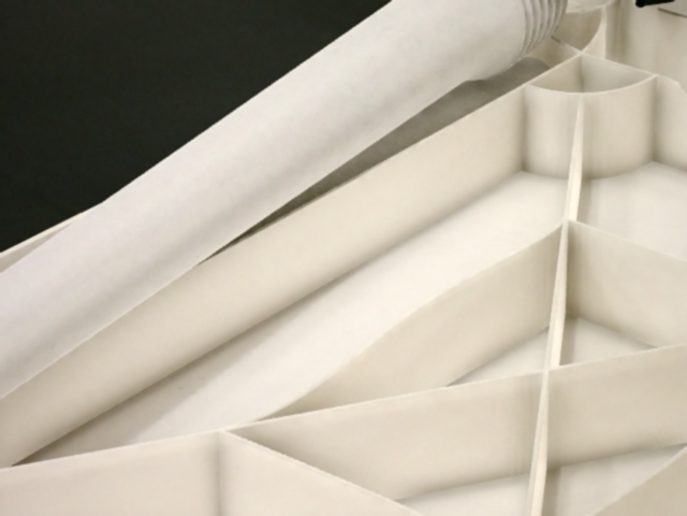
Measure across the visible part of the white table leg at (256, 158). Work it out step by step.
Real size ≈ 3.6 cm
Endpoints: (228, 114), (286, 203)
Size in the image = sqrt((286 - 228)^2 + (203 - 114)^2) = 106 px
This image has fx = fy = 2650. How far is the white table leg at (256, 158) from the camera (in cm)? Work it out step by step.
Distance = focal length * real size / size in the image = 2650 * 3.6 / 106 = 90.0 cm
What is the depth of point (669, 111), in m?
1.019
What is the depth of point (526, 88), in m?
1.009
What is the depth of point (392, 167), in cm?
95.3
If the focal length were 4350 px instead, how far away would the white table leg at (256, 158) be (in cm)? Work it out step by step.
Distance = focal length * real size / size in the image = 4350 * 3.6 / 106 = 147.7 cm
